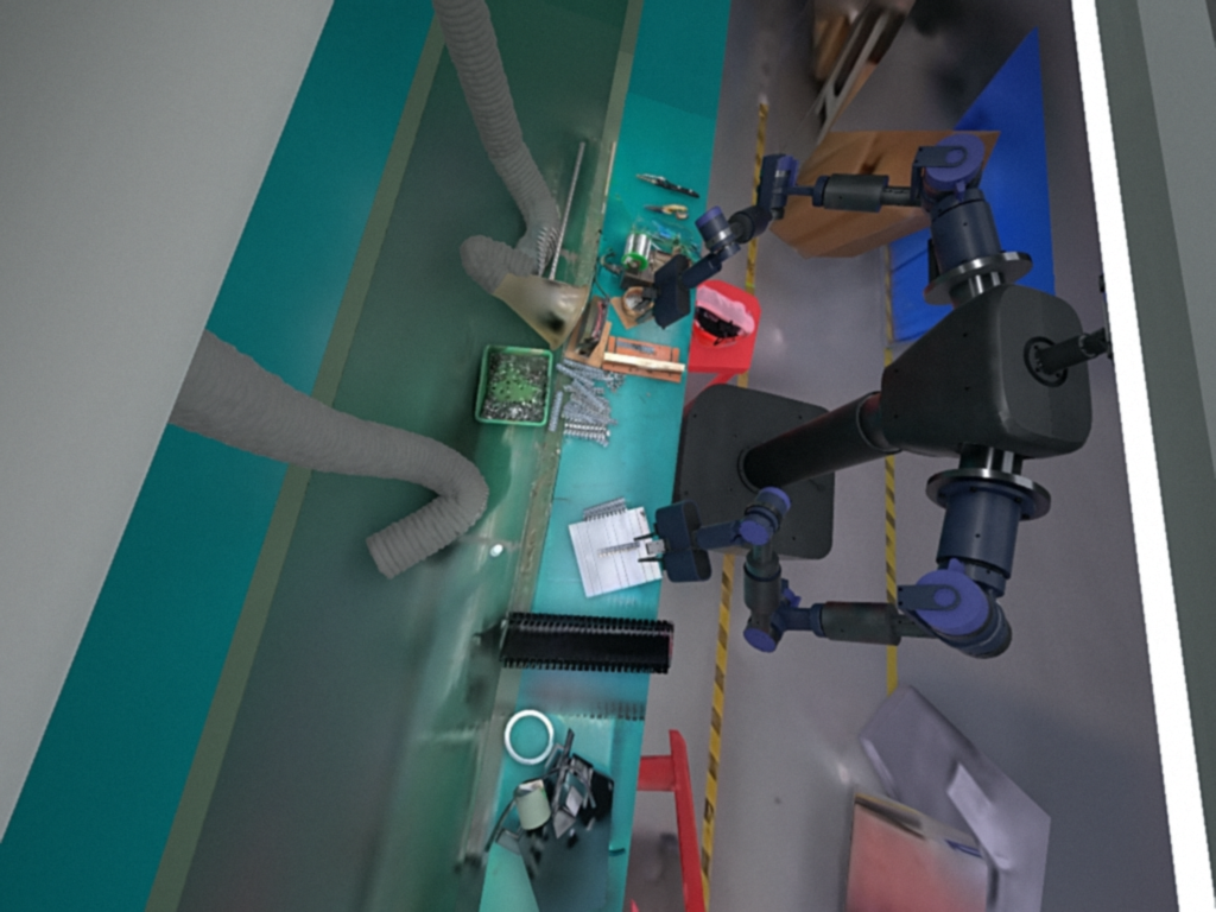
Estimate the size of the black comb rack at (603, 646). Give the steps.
Actual span ≈ 39.6 cm
Opposite edges: (500, 639), (671, 646)
Span in the image = √((671 - 500)² + (646 - 639)²) = 171 px
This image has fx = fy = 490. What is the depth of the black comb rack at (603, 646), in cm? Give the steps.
Distance = focal length × actual span / span in the image = 490 × 39.6 / 171 = 113.5 cm
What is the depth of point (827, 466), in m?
1.317
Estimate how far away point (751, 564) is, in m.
0.930
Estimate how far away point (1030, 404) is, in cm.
79.1
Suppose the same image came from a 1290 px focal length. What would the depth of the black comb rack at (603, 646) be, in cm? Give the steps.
Distance = focal length × actual span / span in the image = 1290 × 39.6 / 171 = 298.7 cm
